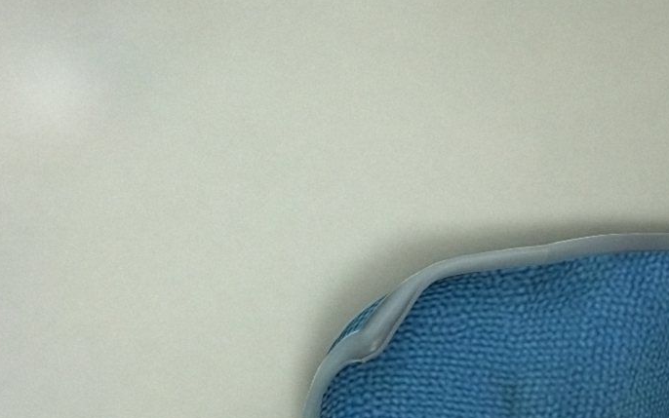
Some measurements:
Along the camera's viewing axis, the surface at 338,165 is 117 mm out.
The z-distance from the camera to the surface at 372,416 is 111 mm.
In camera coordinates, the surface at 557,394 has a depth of 115 mm.
